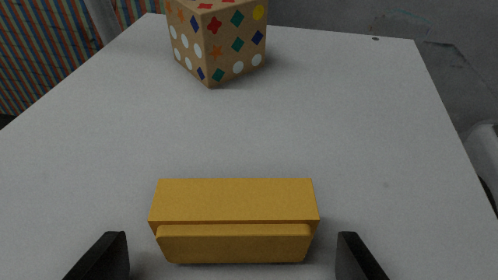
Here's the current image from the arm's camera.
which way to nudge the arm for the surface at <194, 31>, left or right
left

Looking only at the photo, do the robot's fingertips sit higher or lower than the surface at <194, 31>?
lower

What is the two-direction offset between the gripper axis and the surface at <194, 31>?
left: 1.2 inches, then up: 3.9 inches

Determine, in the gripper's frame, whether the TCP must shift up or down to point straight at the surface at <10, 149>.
up

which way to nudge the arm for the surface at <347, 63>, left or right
right

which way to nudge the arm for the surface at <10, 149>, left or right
left

